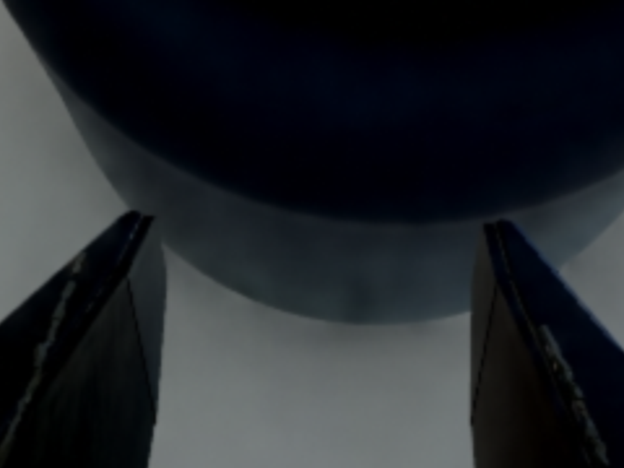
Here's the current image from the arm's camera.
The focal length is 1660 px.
Q1. Is it the spot at (230, 84) or the spot at (19, 310) that's farther from the camera? Answer in JSON.
A1. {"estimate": "spot at (230, 84)"}

Q2. Next, the distance between the spot at (230, 84) and the spot at (451, 131). Answer in cm. Answer in JSON.
A2. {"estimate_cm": 3.0}

Q3. From where this photo was taken, how far away is the spot at (196, 310)? Answer in cm. Answer in JSON.
A3. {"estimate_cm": 38.2}

Q4. Can you tell me which is farther away, the spot at (391, 419) or the spot at (612, 175)? Answer in JSON.
A4. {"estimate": "spot at (391, 419)"}

Q5. At what distance from the camera does the spot at (451, 131) appear? Answer in cm. Answer in JSON.
A5. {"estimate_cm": 22.1}

Q6. Please tell me the depth of the spot at (204, 248) as seen from the camera. Answer in cm. Answer in JSON.
A6. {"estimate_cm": 31.6}

